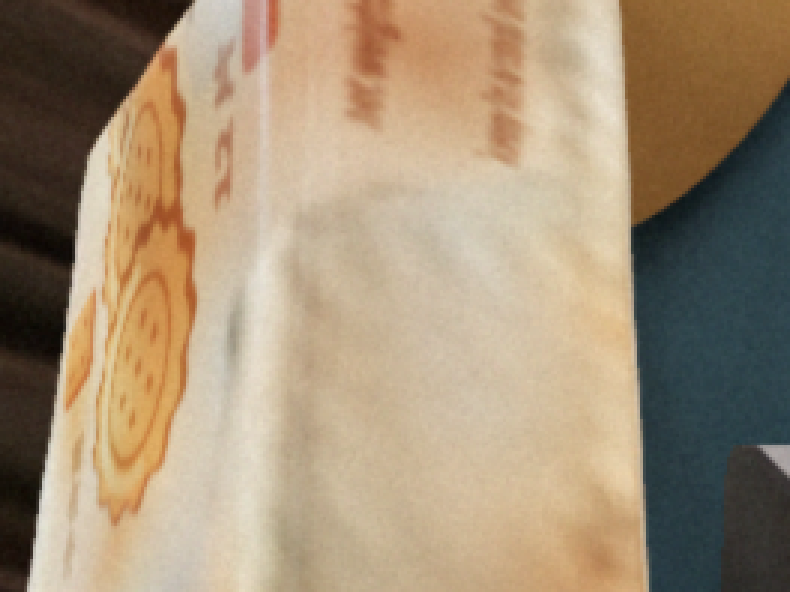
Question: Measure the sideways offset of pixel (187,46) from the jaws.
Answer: left 0.5 inches

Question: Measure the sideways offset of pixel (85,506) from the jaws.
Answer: left 1.1 inches

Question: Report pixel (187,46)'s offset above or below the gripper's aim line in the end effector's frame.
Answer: up 1.9 inches

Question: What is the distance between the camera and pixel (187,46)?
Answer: approx. 4.7 inches

